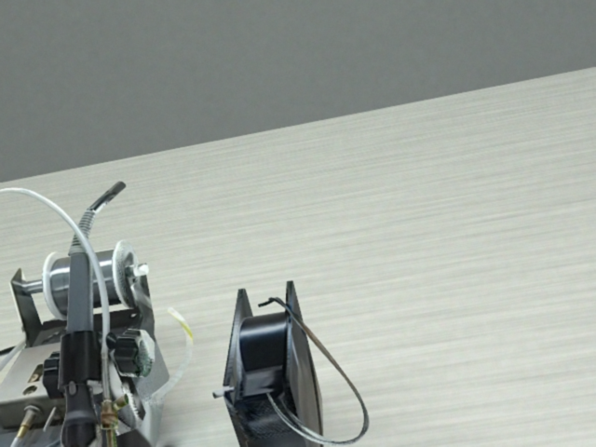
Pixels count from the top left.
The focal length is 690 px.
distance from camera to the spot at (108, 334) (cm)?
40.9
distance from camera to the spot at (141, 352) (cm)?
41.8
distance from camera to the black fan at (281, 368) (cm)?
40.8
distance from camera to the spot at (112, 341) (cm)?
41.1
distance from camera to the spot at (155, 418) (cm)?
55.6
